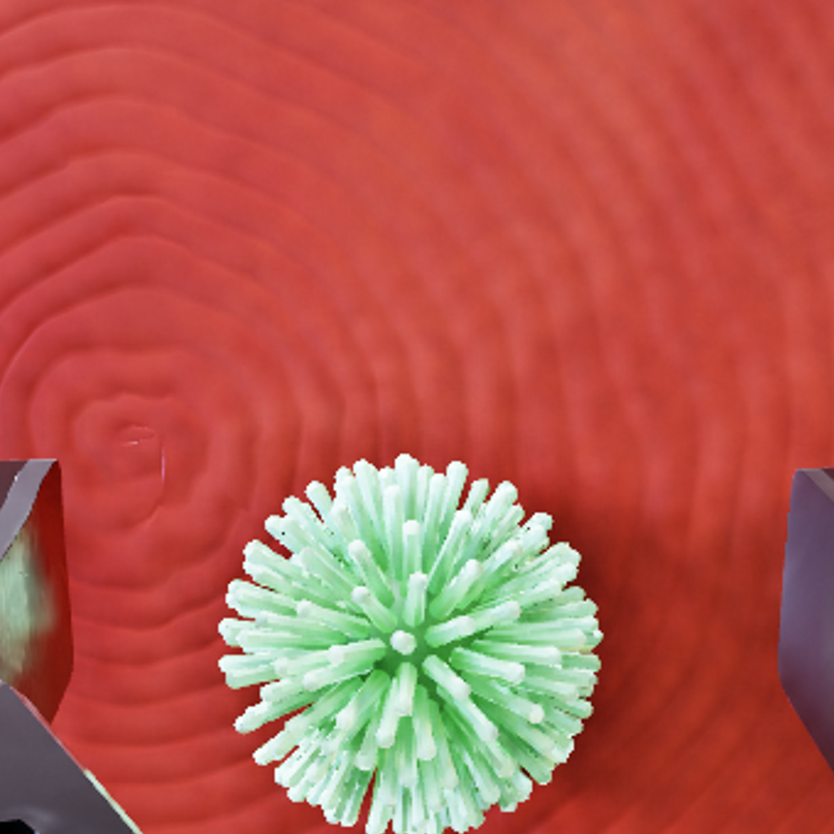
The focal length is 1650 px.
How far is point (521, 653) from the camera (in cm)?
15.3
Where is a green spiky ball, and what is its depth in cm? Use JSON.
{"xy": [398, 690], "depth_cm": 14.9}
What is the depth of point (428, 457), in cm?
17.9
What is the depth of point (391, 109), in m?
0.175
